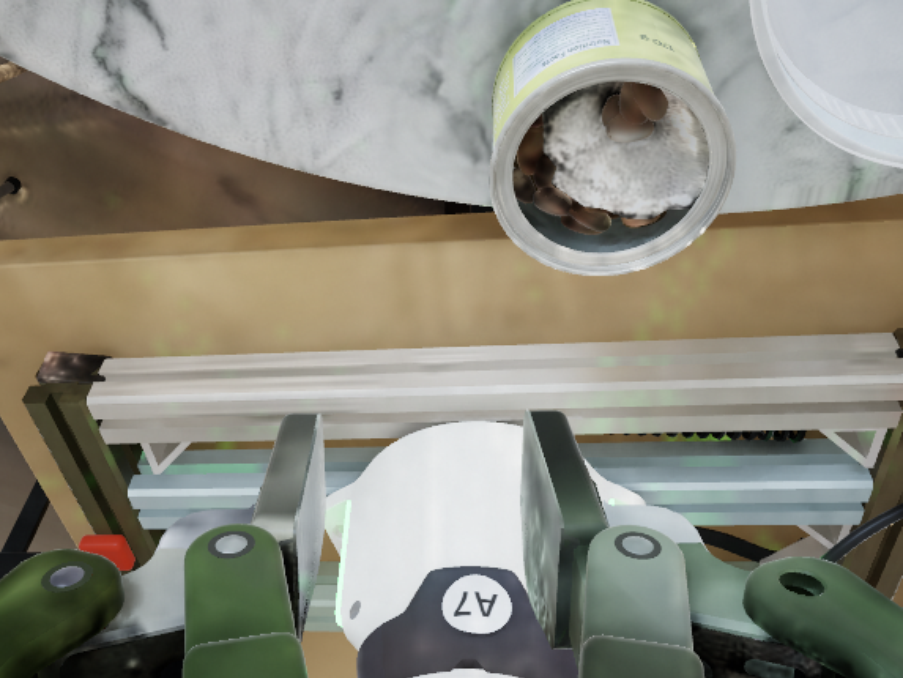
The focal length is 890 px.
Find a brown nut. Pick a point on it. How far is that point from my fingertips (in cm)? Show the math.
Where the fingertips would meet: at (421, 459), depth ≈ 15.7 cm
Brown nut: at (558, 201), depth ≈ 34.6 cm
Ahead = object depth - fingertip depth = 34.6 - 15.7 = 18.9 cm
Right of the fingertips ≈ 5.8 cm
Down from the fingertips ≈ -8.3 cm
Straight-line distance = sqrt(ahead^2 + right^2 + down^2) = sqrt(18.9^2 + 5.8^2 + (-8.3)^2) = 21.4 cm
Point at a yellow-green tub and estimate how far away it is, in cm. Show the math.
Position in the image: (563, 51)
Edge pixels: (493, 137), (734, 137)
Span in pixels = 734 - 493 = 241 px
True span ≈ 8.3 cm
Depth = focal length * true span / span in pixels = 890 * 8.3 / 241 = 30.7 cm
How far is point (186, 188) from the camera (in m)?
1.275
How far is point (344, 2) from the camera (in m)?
0.344
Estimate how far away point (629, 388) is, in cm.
45.7
